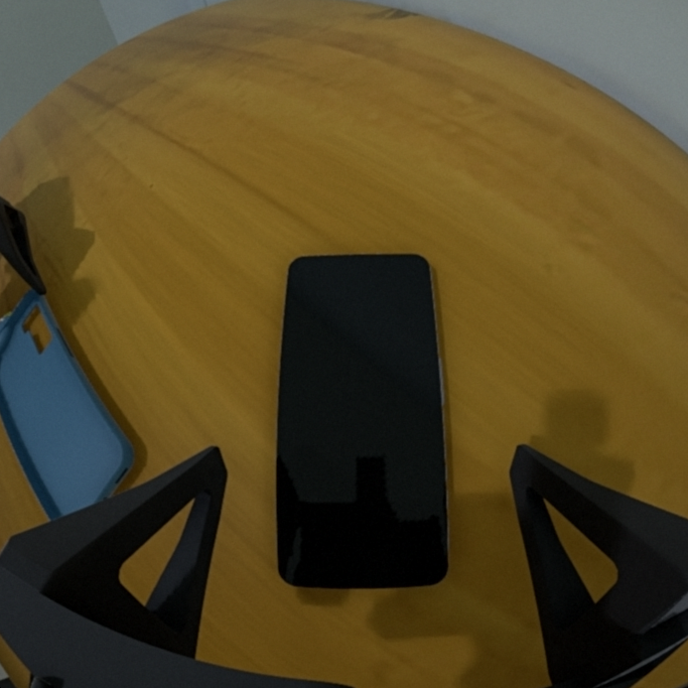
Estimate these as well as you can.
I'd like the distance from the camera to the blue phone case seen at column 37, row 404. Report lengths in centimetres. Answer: approx. 17.0 centimetres
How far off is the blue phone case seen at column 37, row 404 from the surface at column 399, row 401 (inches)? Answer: approx. 9.0 inches
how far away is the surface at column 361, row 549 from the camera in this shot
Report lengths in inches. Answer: approx. 5.2 inches
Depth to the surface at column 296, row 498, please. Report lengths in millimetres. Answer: approx. 141 millimetres
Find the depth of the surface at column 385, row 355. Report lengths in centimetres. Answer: approx. 16.0 centimetres
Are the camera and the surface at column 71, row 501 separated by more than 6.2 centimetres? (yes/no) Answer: yes
